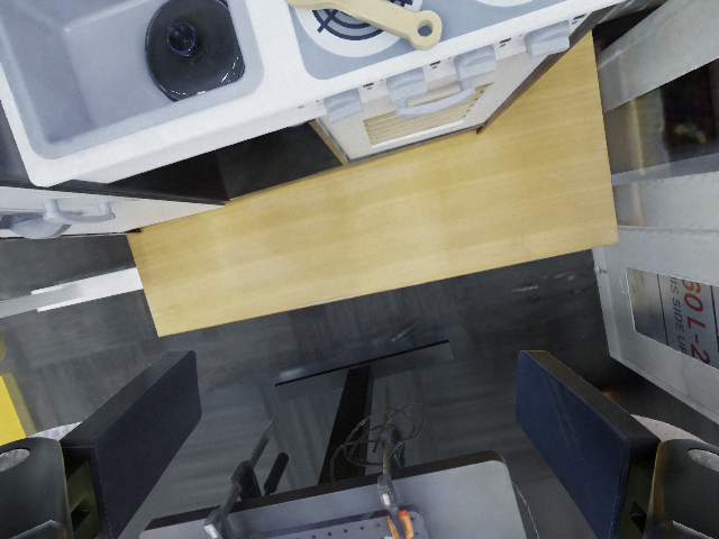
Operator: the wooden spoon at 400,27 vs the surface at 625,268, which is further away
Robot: It's the surface at 625,268.
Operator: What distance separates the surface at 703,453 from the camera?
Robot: Depth: 2.0 in.
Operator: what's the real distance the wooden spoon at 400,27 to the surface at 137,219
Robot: Roughly 25.6 in.
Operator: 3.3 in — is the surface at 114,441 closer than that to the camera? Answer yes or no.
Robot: Yes.
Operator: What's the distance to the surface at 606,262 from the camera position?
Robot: Roughly 41.8 in from the viewpoint.
